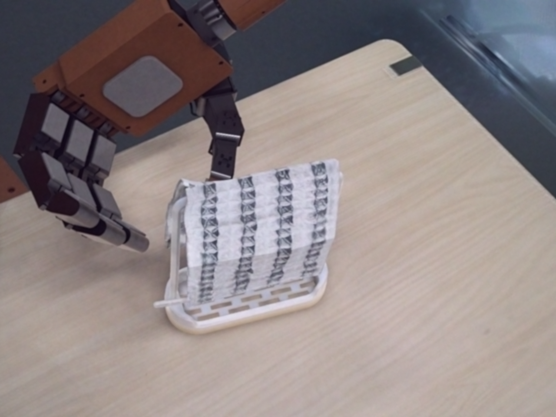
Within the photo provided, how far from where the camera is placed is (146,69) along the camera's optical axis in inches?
32.10

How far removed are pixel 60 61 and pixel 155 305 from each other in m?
0.24

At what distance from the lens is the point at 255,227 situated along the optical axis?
0.75 m

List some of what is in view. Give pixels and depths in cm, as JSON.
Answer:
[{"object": "white dish towel", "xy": [239, 216], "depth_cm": 74.2}]

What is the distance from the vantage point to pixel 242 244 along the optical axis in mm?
755

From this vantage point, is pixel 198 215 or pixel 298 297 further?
pixel 298 297

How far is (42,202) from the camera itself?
0.77 m

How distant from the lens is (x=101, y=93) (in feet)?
2.70

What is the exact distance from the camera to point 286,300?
885 millimetres

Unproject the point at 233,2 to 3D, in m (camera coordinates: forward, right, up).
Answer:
(0.794, -0.041, 0.186)

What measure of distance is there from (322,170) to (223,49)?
0.645ft

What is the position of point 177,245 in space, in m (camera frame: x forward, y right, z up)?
(0.777, -0.089, -0.033)

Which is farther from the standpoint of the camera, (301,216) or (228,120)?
(228,120)

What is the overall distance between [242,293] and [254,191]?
0.19 metres

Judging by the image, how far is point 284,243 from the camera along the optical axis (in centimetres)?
76.7

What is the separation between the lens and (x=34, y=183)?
78.2 centimetres

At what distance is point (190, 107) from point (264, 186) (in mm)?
203

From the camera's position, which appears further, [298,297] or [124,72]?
[298,297]
